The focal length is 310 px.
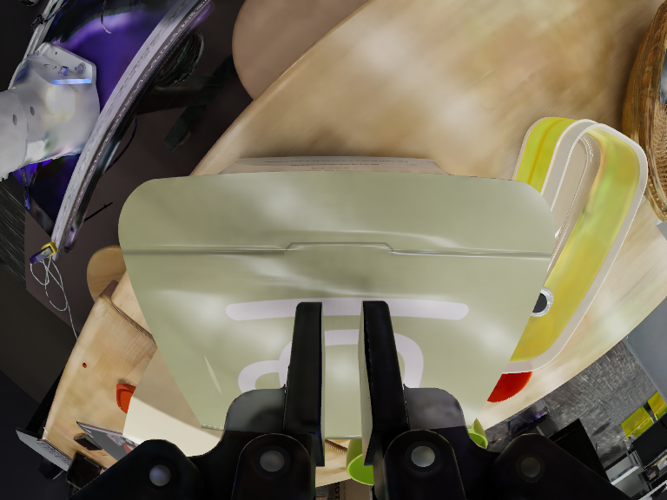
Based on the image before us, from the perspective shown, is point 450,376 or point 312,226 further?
point 450,376

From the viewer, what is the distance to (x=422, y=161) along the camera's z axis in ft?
0.740

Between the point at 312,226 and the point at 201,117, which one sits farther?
the point at 201,117

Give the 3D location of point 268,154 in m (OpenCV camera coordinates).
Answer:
(-0.051, -0.075, 0.232)

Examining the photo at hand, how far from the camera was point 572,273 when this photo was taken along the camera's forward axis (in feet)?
0.798

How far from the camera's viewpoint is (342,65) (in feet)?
0.651

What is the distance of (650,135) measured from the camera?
14.1 cm

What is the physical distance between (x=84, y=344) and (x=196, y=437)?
25.9 centimetres

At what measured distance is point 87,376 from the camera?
0.401 m

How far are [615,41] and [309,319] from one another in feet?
1.192

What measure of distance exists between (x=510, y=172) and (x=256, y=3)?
0.491 metres

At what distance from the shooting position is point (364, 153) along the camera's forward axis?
231mm

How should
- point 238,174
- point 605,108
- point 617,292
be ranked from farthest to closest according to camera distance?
point 617,292 → point 605,108 → point 238,174

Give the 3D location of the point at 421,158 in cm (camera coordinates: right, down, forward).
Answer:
(7.0, -7.3, 23.2)

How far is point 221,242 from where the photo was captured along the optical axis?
9.1 centimetres

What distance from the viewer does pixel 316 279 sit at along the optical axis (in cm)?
9.6

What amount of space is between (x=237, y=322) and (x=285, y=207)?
0.047m
